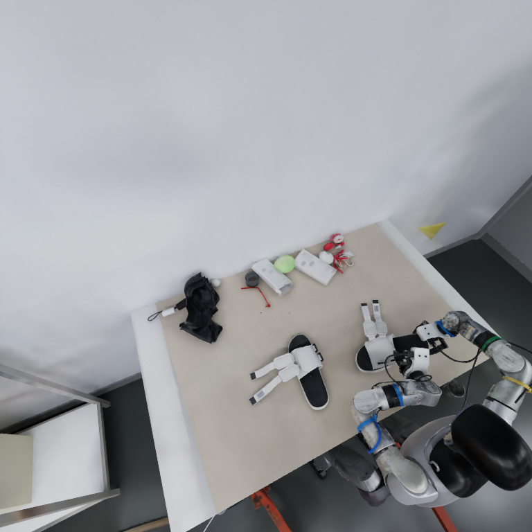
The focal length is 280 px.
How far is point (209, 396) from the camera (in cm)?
100.2
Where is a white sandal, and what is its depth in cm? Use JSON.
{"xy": [298, 356], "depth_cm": 103.7}
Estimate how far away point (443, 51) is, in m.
0.841
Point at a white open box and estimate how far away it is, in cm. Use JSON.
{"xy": [271, 276], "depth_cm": 123.0}
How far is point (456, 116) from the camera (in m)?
1.094
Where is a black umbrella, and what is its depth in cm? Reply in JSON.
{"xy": [195, 304], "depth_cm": 109.4}
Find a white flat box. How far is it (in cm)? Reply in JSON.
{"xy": [321, 274], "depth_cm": 127.1}
